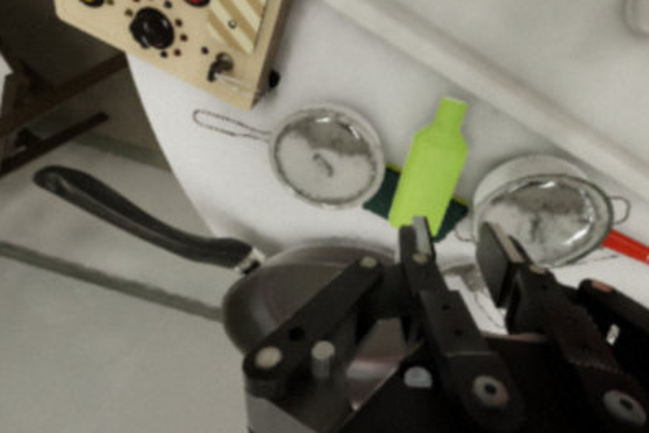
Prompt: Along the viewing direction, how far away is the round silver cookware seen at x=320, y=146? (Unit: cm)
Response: About 27.6 cm.

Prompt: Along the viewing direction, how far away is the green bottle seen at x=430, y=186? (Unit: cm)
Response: About 26.8 cm.

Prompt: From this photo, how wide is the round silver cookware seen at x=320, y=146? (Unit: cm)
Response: About 9.3 cm.

